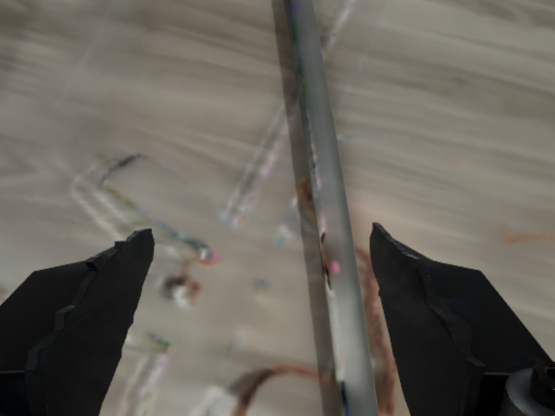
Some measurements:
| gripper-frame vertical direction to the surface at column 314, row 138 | down |
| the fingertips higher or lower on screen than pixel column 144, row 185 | lower |
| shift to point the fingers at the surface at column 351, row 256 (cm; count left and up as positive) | [-5, -10] |
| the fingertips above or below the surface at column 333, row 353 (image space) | above |
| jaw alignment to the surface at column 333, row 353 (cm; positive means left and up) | [-4, -15] |
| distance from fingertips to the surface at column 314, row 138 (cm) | 24 |
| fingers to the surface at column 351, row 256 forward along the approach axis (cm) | 18 |
